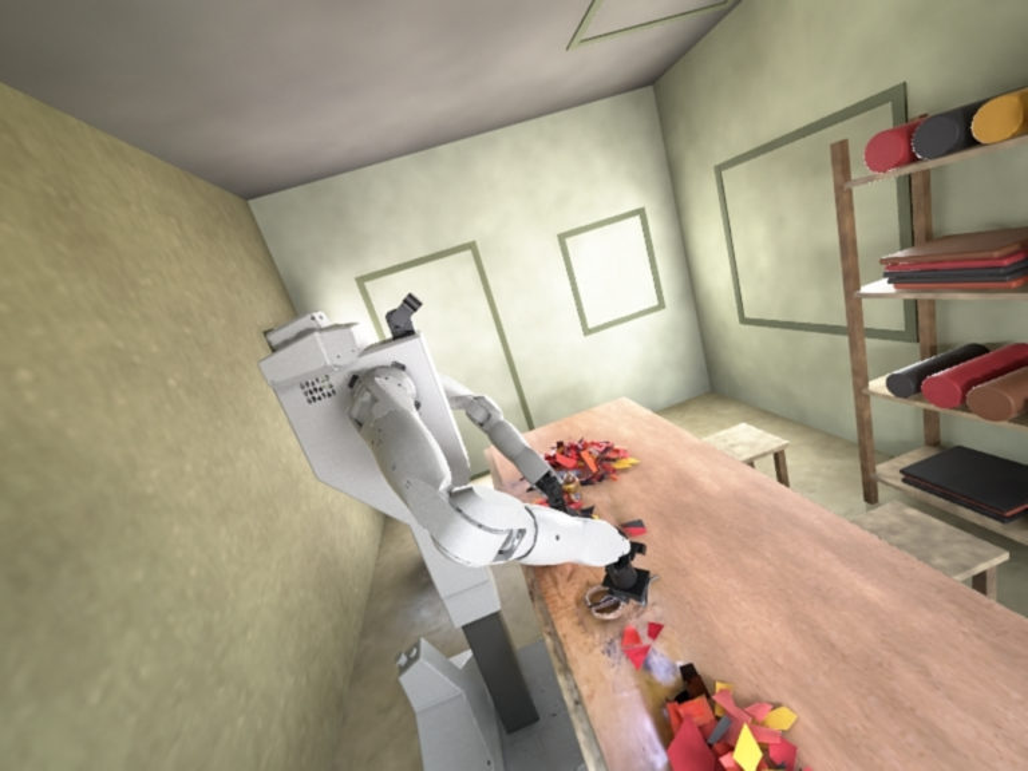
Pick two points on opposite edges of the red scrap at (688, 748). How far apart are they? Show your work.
Physical size ~ 7.6 cm
Edges: (669, 759), (703, 740)
Size in pixels = sqrt((703 - 669)**2 + (759 - 740)**2) = 39 px
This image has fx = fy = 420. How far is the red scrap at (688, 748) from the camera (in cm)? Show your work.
Distance from the camera = focal length * physical size / size in pixels = 420 * 7.6 / 39 = 81.8 cm
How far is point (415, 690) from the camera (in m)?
1.364
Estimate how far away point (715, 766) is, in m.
0.782
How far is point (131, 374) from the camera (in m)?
1.462
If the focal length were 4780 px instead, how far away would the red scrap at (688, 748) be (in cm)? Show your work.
Distance from the camera = focal length * physical size / size in pixels = 4780 * 7.6 / 39 = 931.5 cm
